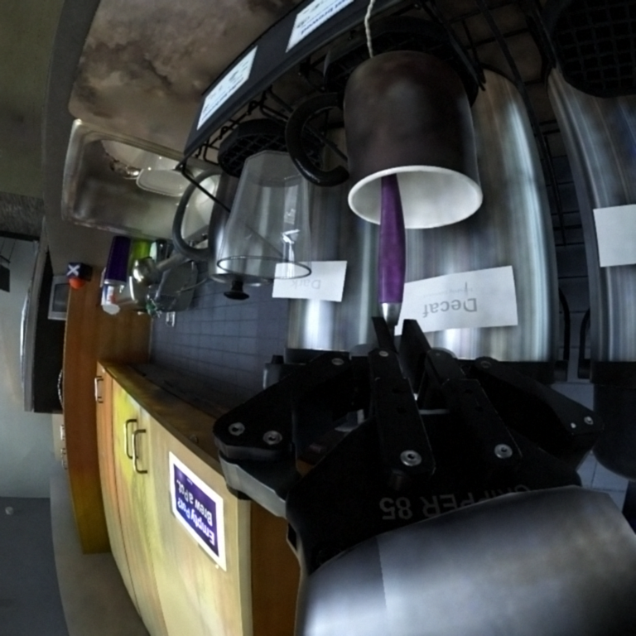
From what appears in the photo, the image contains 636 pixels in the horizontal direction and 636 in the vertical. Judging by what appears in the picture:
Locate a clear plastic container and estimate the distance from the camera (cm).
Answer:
(249, 248), 26.9 cm

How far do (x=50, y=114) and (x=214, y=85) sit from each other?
11.13 inches

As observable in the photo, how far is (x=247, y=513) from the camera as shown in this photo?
0.333m

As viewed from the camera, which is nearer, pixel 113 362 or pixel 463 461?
pixel 463 461

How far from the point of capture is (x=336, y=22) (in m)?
0.151

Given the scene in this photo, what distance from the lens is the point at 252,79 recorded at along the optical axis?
0.721ft

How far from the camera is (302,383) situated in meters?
0.106

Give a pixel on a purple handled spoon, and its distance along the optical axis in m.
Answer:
(395, 287), 0.164 m

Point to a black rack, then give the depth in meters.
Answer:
(320,16), 0.164 meters

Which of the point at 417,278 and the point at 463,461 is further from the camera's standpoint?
the point at 417,278

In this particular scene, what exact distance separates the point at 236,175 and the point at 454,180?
24.9 centimetres

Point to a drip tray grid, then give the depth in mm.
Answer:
(558, 45), 114 mm

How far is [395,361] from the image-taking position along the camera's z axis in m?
0.119

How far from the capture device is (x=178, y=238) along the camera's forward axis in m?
0.418

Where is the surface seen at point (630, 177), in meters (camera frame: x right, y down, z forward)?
(0.221, -0.099, 0.141)

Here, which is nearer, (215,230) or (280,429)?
(280,429)

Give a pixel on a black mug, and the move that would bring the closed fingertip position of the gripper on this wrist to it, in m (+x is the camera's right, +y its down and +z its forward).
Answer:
(428, 140), offset (0.018, -0.100, -0.025)

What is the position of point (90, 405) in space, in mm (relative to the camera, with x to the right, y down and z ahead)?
(-1183, 454, 1381)

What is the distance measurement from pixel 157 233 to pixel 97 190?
0.240 meters

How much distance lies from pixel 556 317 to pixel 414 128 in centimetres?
18.7

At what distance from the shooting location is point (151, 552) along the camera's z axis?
0.617m

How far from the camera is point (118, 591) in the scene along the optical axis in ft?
3.325
